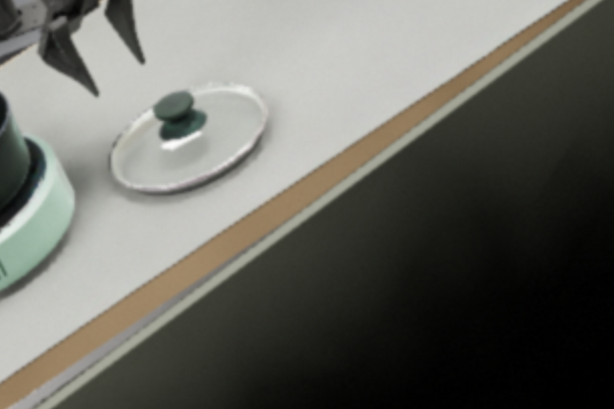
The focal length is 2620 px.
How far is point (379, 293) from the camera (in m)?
2.006
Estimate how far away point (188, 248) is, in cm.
291.0
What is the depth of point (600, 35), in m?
2.023
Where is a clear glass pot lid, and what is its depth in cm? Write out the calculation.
Position in the image: (176, 127)
Endpoints: (113, 177), (265, 100)
Size in pixels = sqrt((265 - 113)^2 + (177 - 100)^2) = 170 px
Real size ≈ 19.7 cm
Distance from the camera = focal length * real size / size in pixels = 2620 * 19.7 / 170 = 303.6 cm
